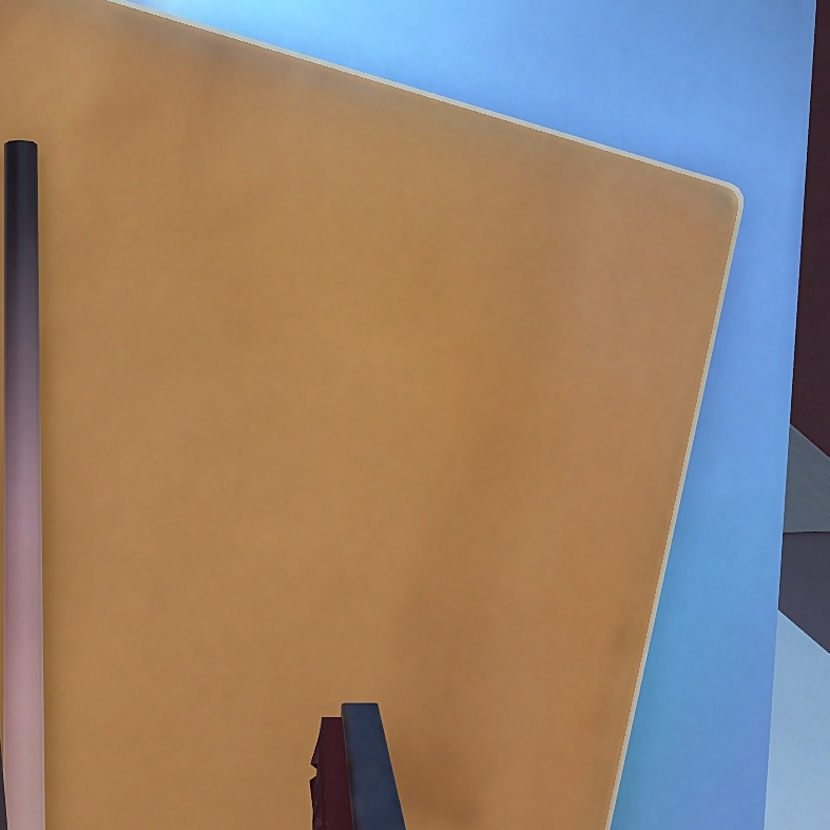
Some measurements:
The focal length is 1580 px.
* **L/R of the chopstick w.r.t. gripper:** left
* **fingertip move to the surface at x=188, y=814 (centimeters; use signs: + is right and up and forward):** [0, -5, 5]
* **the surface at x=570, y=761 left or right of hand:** right
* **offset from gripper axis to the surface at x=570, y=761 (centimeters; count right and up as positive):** [6, -5]
